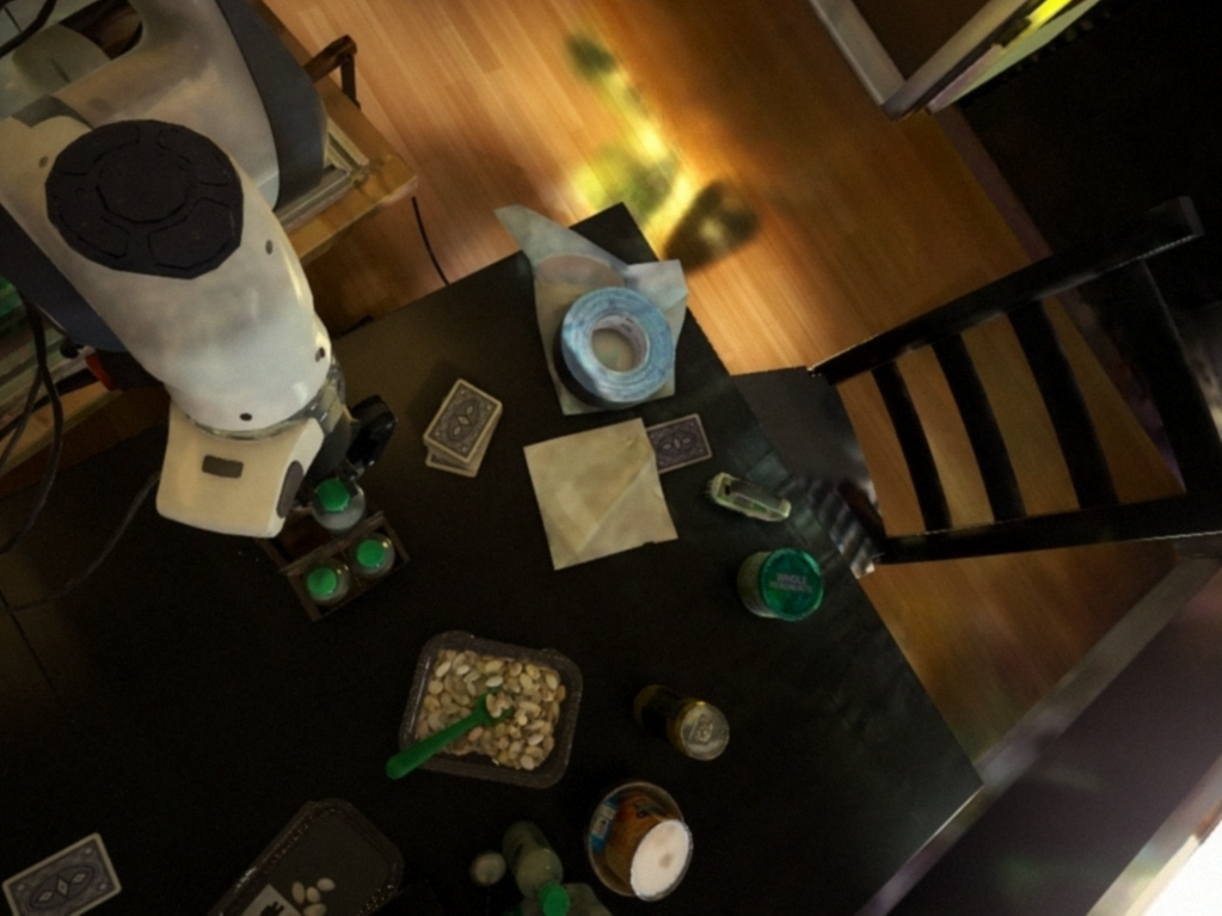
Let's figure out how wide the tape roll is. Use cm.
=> around 16.0 centimeters
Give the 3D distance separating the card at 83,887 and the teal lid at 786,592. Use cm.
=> around 81.6 centimeters
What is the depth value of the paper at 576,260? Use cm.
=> around 94.8 centimeters
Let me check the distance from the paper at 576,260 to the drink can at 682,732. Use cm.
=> around 59.6 centimeters
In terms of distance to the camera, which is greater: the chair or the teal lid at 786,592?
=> the chair
